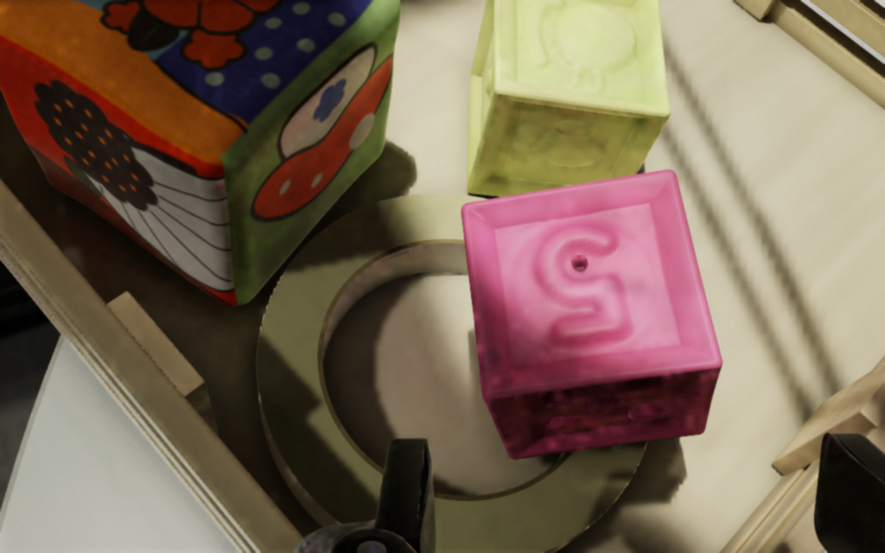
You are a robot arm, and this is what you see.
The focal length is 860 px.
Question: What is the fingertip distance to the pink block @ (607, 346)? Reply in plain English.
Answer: I'd put it at 3.4 cm.

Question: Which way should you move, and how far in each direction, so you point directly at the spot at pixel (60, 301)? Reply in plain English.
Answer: 12.3 cm left and 2.1 cm up should do it.

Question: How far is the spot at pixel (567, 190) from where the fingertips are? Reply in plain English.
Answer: That's about 7.2 cm.

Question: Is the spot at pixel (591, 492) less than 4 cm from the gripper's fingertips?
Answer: no

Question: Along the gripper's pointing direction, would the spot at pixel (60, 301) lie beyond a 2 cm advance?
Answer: yes

